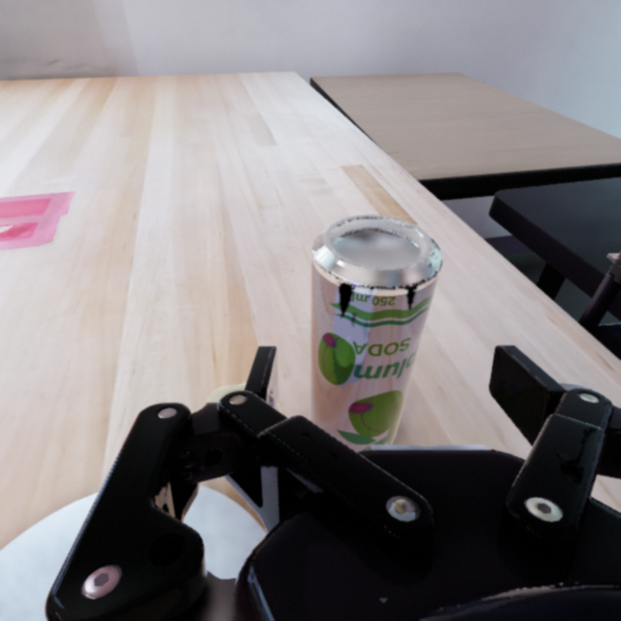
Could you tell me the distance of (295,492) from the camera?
9.9 centimetres

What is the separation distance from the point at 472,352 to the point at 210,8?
3.641ft

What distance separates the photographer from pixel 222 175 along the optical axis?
553mm

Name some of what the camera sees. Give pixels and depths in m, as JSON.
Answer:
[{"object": "flat pink-red rectangle", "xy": [33, 214], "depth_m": 0.454}, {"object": "slim drink can", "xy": [354, 282], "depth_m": 0.146}]

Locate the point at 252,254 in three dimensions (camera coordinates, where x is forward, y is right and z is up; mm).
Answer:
(400, -58, 56)

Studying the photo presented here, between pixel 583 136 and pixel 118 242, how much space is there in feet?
2.669

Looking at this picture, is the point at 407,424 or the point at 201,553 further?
the point at 407,424

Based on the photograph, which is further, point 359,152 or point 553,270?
point 553,270

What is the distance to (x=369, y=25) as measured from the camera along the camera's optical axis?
1.096 metres

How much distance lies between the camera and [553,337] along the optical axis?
0.315 meters

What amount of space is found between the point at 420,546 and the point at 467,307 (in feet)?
0.986

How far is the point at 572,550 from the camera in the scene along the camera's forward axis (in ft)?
0.222

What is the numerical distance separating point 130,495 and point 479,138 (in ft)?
2.649

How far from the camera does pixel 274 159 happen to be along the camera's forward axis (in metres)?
0.600

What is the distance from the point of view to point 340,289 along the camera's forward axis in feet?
0.494

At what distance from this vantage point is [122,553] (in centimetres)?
6.8

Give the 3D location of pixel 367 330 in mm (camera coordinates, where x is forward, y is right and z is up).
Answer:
(158, 22, -8)

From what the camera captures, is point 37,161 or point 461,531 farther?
point 37,161
